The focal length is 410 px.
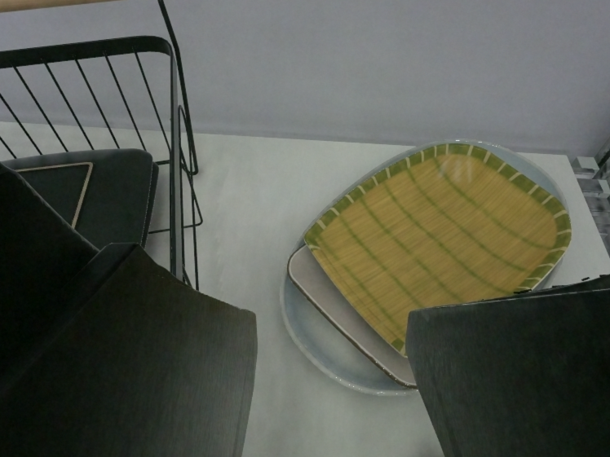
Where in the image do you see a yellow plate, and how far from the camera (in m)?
(473, 248), 0.375 m

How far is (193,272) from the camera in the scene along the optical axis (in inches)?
15.65

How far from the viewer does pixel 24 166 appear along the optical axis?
390 millimetres

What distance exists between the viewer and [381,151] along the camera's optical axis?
0.499 m

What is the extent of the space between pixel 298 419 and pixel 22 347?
328 mm

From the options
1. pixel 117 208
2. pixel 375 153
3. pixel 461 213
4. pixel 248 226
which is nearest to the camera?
pixel 117 208

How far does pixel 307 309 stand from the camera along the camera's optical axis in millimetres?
357

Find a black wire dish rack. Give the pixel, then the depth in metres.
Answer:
[120,49], 0.366 metres

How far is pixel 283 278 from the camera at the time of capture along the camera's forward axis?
1.147 ft

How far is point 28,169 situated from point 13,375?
17.46 inches

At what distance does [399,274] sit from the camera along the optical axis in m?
0.359

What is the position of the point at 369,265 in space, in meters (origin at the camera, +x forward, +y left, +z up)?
(0.364, -0.058, -0.033)

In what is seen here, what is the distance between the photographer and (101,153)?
40.5 cm

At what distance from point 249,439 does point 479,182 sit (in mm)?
314

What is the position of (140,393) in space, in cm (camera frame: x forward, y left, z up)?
(3.3, 1.3, -1.3)

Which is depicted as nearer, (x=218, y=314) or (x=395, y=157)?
(x=218, y=314)

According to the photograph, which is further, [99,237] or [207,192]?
[207,192]

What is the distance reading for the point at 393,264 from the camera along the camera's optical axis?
0.366 meters

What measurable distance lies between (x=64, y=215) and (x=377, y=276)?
0.903 feet
